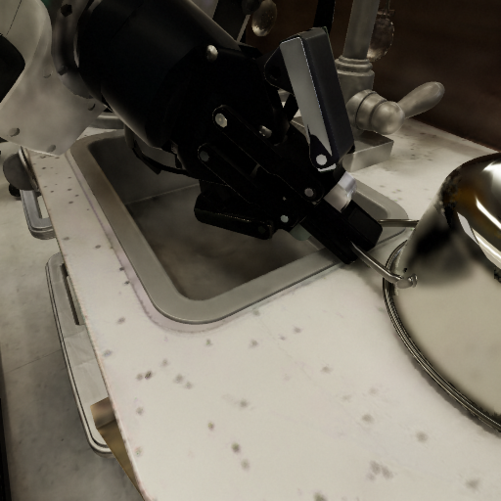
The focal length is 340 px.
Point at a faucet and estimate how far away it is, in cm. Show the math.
Position in the image: (360, 23)
Edge pixels: (348, 26), (372, 31)
Span in pixels = sqrt((372 - 348)**2 + (31 - 26)**2) = 25 px
True span ~ 1.9 cm
Distance from the camera = focal length * true span / span in pixels = 340 * 1.9 / 25 = 25.8 cm
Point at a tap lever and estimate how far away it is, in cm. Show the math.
Position in the image: (376, 116)
Edge pixels: (356, 119), (438, 102)
Span in pixels = sqrt((438 - 356)**2 + (119 - 102)**2) = 84 px
True span ~ 7.1 cm
Distance from the camera = focal length * true span / span in pixels = 340 * 7.1 / 84 = 28.7 cm
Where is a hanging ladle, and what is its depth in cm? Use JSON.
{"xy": [257, 16], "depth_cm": 46.9}
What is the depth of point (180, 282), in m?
0.276
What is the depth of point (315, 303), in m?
0.177
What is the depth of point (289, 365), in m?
0.150
